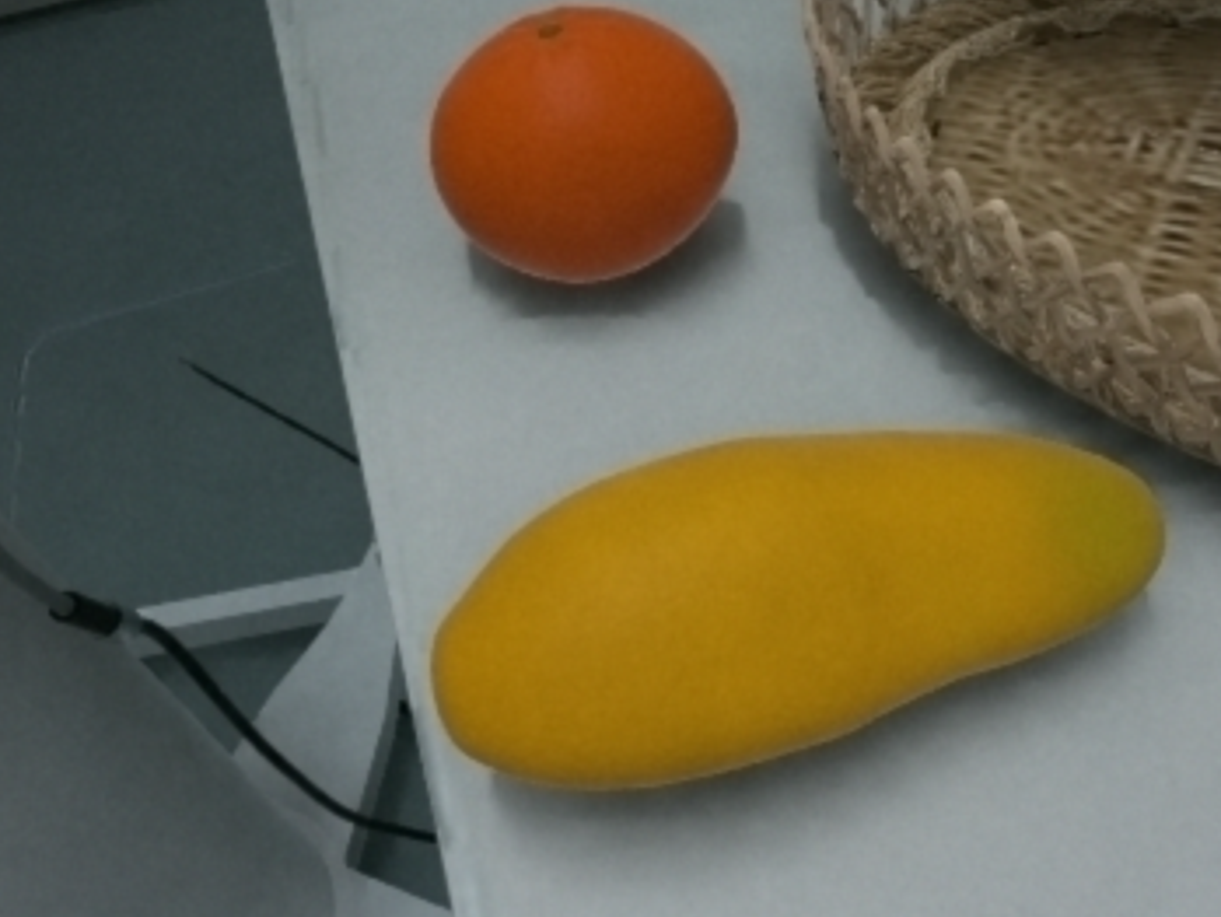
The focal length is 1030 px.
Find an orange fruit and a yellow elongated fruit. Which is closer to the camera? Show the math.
Orange fruit: pixel (613, 131), depth: about 24.3 cm
Yellow elongated fruit: pixel (837, 540), depth: about 16.7 cm
Compare the depths: 16.7 < 24.3
Answer: yellow elongated fruit
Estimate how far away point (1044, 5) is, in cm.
34.5
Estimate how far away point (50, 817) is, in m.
0.481
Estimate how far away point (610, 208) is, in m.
0.252
